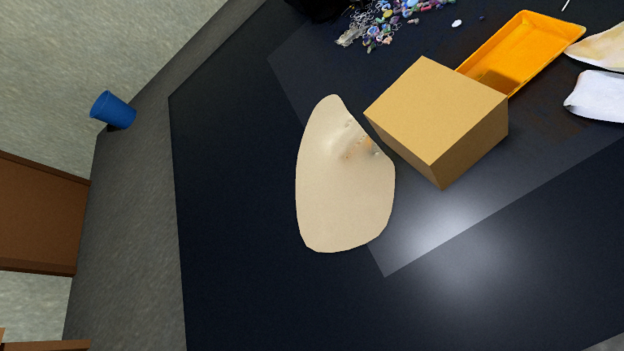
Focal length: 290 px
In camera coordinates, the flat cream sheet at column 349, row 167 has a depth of 117.4 cm.
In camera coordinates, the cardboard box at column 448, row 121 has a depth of 81.5 cm.
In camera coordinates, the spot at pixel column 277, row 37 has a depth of 190.8 cm.
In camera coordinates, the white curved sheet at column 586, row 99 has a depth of 80.3 cm.
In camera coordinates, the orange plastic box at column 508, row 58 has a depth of 100.5 cm.
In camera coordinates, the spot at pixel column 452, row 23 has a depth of 119.5 cm.
